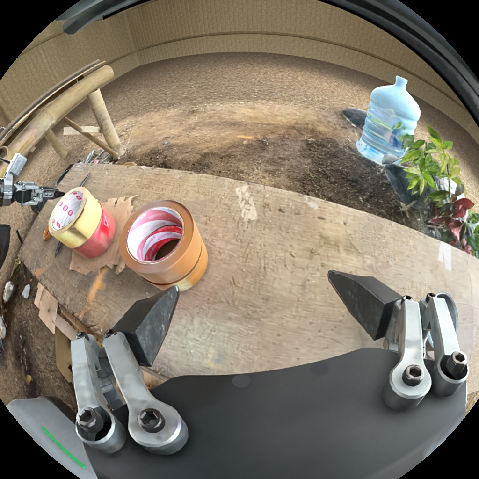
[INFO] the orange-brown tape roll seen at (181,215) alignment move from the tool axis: left 0.08 metres; up 0.03 metres
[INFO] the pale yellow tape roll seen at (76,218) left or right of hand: left
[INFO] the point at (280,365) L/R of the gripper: right
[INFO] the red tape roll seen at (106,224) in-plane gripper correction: left 0.25 metres; up 0.02 metres
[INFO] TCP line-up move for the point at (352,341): right 0.15 metres; down 0.14 metres
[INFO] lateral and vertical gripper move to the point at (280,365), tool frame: right 0.05 metres; down 0.16 metres
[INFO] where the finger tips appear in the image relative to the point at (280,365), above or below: above
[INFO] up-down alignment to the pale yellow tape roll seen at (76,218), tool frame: up 0.04 metres
